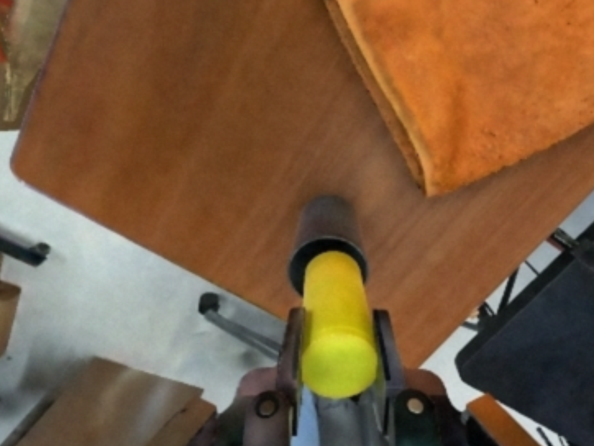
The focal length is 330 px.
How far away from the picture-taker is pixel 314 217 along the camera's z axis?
197 mm

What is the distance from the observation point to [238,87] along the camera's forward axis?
0.201m

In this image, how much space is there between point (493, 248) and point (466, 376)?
0.608 feet

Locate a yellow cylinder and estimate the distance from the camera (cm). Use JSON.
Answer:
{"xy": [332, 291], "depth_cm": 14.3}

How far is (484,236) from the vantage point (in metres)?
0.227

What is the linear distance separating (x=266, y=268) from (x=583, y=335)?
0.321 m

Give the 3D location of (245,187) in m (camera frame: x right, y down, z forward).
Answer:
(-0.032, -0.027, 0.231)

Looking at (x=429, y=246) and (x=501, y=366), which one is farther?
(x=501, y=366)

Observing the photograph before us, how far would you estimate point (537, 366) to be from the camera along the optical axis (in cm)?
33.4

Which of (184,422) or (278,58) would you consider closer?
(184,422)

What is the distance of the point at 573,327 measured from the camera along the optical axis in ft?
1.012

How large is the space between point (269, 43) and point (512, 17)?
0.132m

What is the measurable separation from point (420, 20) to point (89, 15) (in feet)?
0.620

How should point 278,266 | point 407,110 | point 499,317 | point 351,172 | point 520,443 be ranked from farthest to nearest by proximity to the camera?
point 499,317, point 278,266, point 351,172, point 407,110, point 520,443

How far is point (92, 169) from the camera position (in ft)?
0.778

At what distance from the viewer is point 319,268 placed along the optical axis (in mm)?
163

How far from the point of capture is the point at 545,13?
0.140 m

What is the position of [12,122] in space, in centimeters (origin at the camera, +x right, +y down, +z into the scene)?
(-19.6, -7.5, 25.0)
